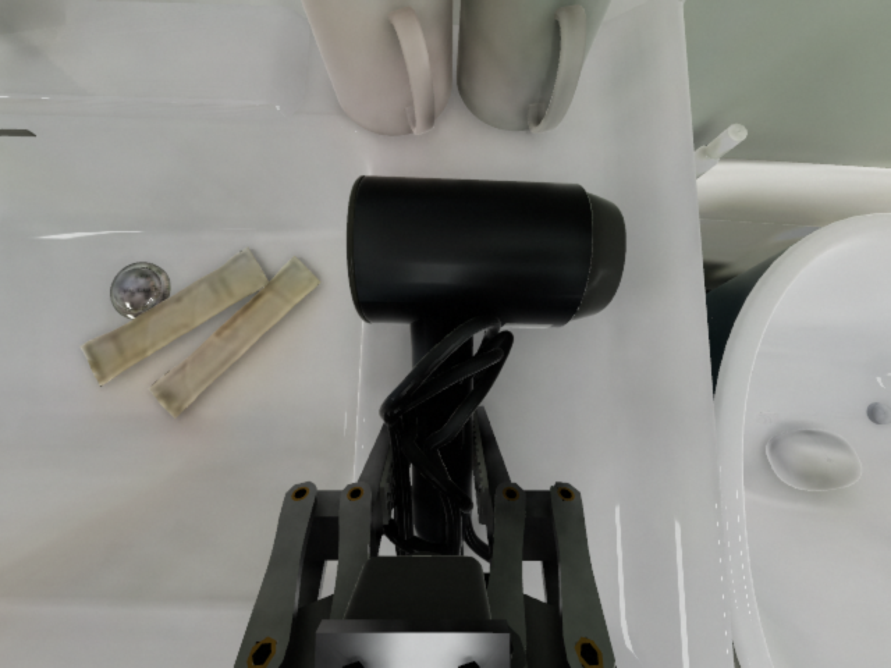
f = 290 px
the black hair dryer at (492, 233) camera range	0.12m
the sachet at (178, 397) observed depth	0.31m
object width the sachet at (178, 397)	0.04m
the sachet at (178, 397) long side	0.21m
